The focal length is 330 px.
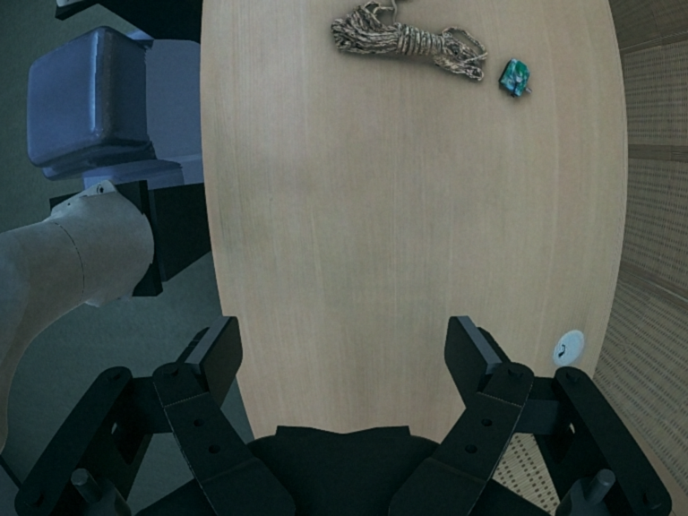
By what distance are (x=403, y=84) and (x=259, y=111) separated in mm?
192

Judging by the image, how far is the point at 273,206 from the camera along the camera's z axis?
0.426 meters

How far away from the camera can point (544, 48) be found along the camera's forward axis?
1.209 feet

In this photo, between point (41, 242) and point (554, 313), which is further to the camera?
point (554, 313)

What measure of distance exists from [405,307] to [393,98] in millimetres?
289

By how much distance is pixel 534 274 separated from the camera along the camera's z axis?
0.460 meters

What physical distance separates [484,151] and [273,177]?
0.288 m

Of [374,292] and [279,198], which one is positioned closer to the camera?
[279,198]

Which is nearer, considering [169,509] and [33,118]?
[169,509]

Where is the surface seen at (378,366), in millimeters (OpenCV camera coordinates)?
(53, 169, 493)

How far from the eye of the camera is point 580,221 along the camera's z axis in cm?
44.0

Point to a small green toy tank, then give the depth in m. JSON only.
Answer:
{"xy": [512, 81], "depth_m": 0.367}

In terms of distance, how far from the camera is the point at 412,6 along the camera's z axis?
0.357 meters

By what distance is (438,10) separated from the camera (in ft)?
1.173

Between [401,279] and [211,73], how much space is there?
0.389 metres

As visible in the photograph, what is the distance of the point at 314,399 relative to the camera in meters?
0.508

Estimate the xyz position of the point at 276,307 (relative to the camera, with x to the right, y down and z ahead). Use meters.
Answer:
(-0.097, 0.071, 0.463)

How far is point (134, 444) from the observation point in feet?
0.246
